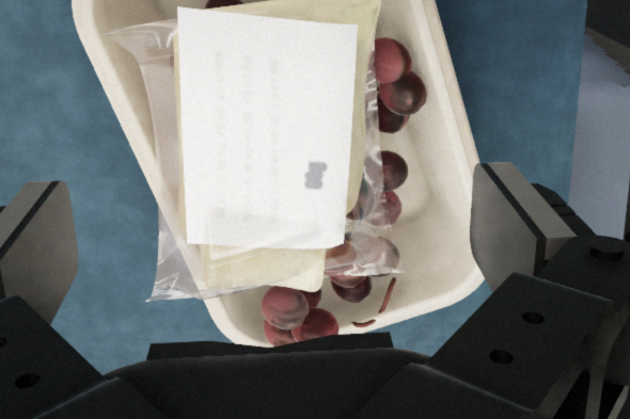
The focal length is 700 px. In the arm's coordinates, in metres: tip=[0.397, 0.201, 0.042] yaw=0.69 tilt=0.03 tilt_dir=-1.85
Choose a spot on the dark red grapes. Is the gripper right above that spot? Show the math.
Dark red grapes: pixel (394, 78)
Spot straight below the gripper: (280, 102)
Offset right in the image: about 0.042 m
Offset up in the image: about -0.005 m, ignoring height (the point only appears above the landing spot because of the viewpoint)
Image right, in the arm's axes = (cos(yaw), sin(yaw)) = (cos(0.69), sin(0.69)) = (0.771, 0.637)
Image up, in the arm's axes = (-sin(yaw), cos(yaw)) = (-0.637, 0.771)
Move = offset right * image right + offset up * image up = 0.042 * (0.771, 0.637) + (-0.005) * (-0.637, 0.771) = (0.036, 0.023) m
Target = tip + move = (0.397, 0.201) + (0.036, 0.023) = (0.433, 0.224) m
Distance to move = sqrt(0.036^2 + 0.023^2) = 0.043 m
Lined up (within 0.02 m)? 0.043 >= 0.02, so no
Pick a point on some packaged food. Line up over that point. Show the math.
Packaged food: pixel (302, 212)
Spot straight below the gripper: (280, 102)
Offset right in the image: about 0.006 m
Offset up in the image: about -0.037 m
Image right, in the arm's axes = (cos(yaw), sin(yaw)) = (cos(0.69), sin(0.69)) = (0.771, 0.637)
Image up, in the arm's axes = (-sin(yaw), cos(yaw)) = (-0.637, 0.771)
Move = offset right * image right + offset up * image up = 0.006 * (0.771, 0.637) + (-0.037) * (-0.637, 0.771) = (0.028, -0.025) m
Target = tip + move = (0.397, 0.201) + (0.028, -0.025) = (0.425, 0.176) m
Distance to move = sqrt(0.028^2 + (-0.025)^2) = 0.038 m
Already lined up (within 0.02 m)? 0.038 >= 0.02, so no
